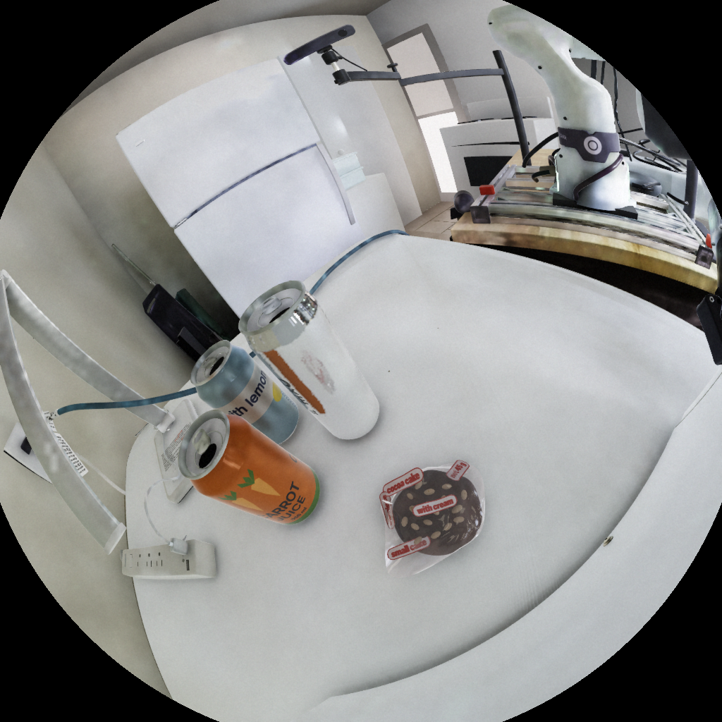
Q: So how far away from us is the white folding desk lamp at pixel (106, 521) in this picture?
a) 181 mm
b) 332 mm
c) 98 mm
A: c
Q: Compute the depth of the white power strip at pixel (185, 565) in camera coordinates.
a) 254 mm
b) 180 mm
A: b
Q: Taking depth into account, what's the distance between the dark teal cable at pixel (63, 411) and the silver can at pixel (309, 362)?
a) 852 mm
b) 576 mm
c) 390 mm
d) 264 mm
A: c
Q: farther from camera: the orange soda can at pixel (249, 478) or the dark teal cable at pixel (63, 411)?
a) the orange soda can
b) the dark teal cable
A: b
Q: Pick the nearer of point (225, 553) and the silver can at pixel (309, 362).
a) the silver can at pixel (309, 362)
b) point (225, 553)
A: a
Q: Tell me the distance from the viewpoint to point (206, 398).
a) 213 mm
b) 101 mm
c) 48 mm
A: a
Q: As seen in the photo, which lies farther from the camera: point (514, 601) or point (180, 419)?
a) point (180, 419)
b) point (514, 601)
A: a
